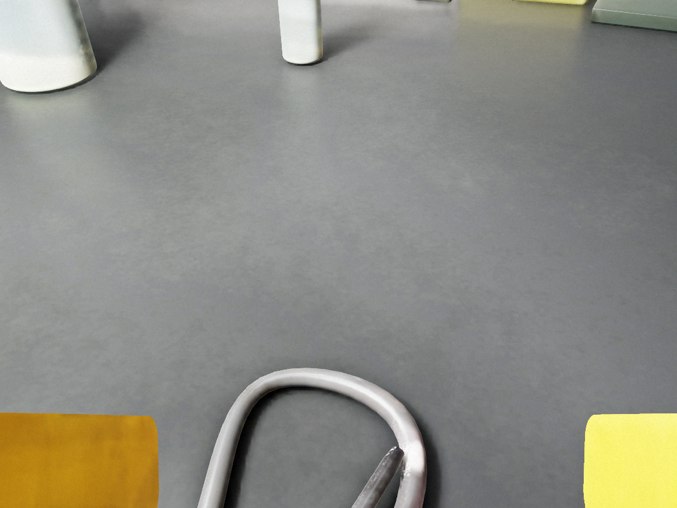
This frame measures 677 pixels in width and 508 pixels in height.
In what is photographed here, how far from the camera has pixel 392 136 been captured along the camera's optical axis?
0.253 m

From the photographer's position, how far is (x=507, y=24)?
35.9 cm

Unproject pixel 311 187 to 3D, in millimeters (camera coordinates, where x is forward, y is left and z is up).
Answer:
(224, 10, 26)

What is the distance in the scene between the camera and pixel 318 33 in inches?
12.07

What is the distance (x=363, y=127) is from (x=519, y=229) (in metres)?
0.091

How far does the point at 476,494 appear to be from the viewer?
0.423 feet

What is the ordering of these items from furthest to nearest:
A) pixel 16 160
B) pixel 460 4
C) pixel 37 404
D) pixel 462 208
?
pixel 460 4, pixel 16 160, pixel 462 208, pixel 37 404

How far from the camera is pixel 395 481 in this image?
132mm

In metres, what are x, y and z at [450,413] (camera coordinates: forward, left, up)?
(0.145, -0.028, -0.040)

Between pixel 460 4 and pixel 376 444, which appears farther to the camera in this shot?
pixel 460 4

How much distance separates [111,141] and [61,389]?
13.2cm

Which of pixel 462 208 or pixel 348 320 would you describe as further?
pixel 462 208

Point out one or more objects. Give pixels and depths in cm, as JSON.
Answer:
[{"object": "white container", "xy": [309, 48], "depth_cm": 30.7}]

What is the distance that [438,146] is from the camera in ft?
0.808

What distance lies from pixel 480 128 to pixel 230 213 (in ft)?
0.392

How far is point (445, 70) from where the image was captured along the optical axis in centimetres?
30.6

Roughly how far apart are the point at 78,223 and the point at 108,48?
0.555ft

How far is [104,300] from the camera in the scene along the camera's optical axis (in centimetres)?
17.9
